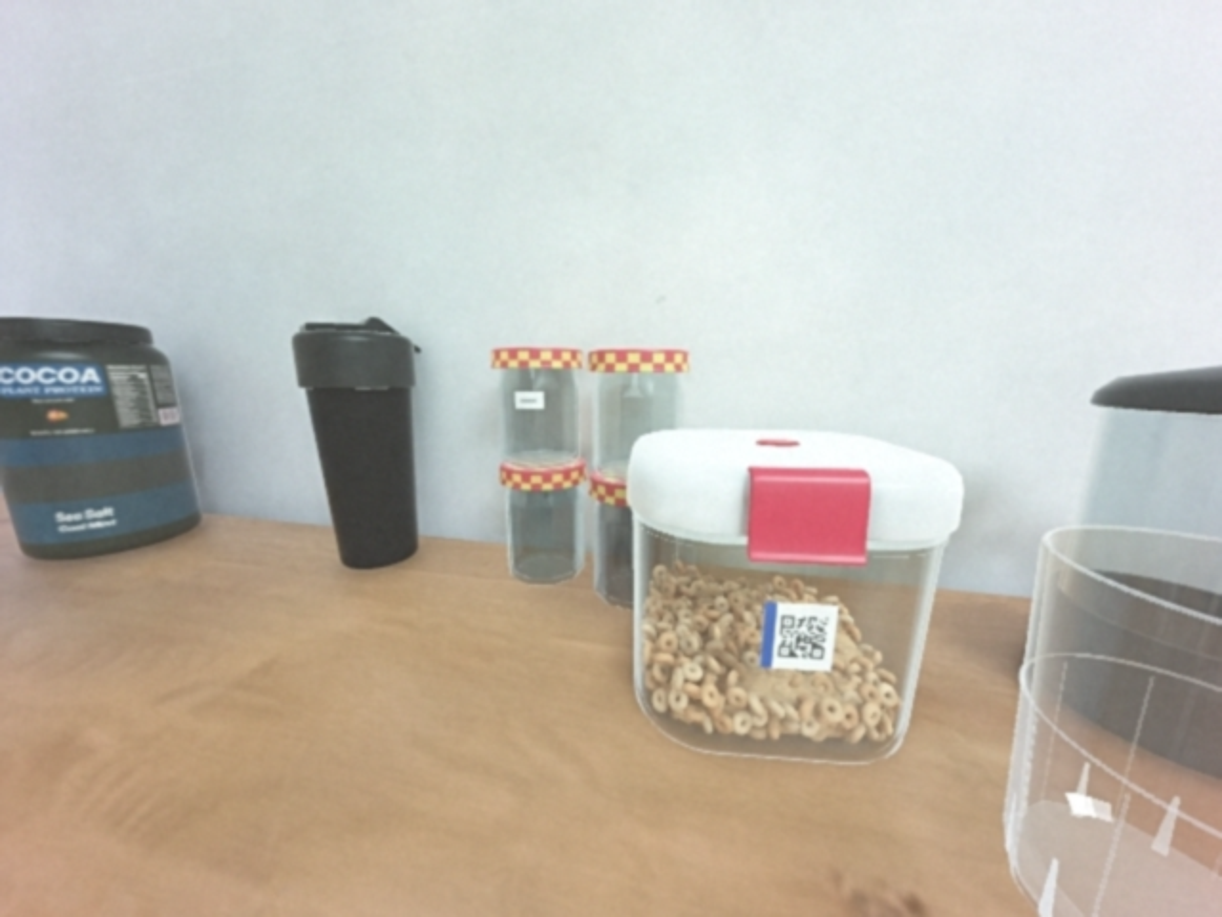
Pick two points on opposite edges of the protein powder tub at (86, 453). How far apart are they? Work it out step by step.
Actual size ≈ 20.9 cm
Edge pixels: (101, 342), (101, 555)
Size in pixels = 555 − 342 = 213 px
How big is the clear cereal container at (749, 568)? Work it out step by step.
Actual size ≈ 16.8 cm
Edge pixels: (773, 758), (799, 430)
Size in pixels = √((799 − 773)² + (758 − 430)²) = 329 px
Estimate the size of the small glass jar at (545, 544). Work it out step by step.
Actual size ≈ 8.2 cm
Edge pixels: (545, 491), (545, 584)
Size in pixels = 584 − 491 = 93 px
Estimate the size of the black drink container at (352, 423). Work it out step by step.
Actual size ≈ 16.6 cm
Edge pixels: (359, 388), (366, 568)
Size in pixels = √((366 − 359)² + (568 − 388)²) = 180 px
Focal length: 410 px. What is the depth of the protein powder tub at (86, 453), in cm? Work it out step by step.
Depth = focal length × actual size / size in pixels = 410 × 20.9 / 213 = 40.2 cm
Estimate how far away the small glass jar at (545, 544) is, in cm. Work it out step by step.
Depth = focal length × actual size / size in pixels = 410 × 8.2 / 93 = 36.2 cm
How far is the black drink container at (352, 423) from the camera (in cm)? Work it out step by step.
Depth = focal length × actual size / size in pixels = 410 × 16.6 / 180 = 37.8 cm
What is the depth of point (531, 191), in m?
0.369
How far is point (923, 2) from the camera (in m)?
0.285
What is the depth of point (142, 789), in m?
0.184
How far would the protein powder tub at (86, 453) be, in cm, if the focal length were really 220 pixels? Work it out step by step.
Depth = focal length × actual size / size in pixels = 220 × 20.9 / 213 = 21.6 cm
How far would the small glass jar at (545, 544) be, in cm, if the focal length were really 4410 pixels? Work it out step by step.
Depth = focal length × actual size / size in pixels = 4410 × 8.2 / 93 = 388.8 cm
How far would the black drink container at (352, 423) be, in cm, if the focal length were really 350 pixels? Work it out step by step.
Depth = focal length × actual size / size in pixels = 350 × 16.6 / 180 = 32.3 cm
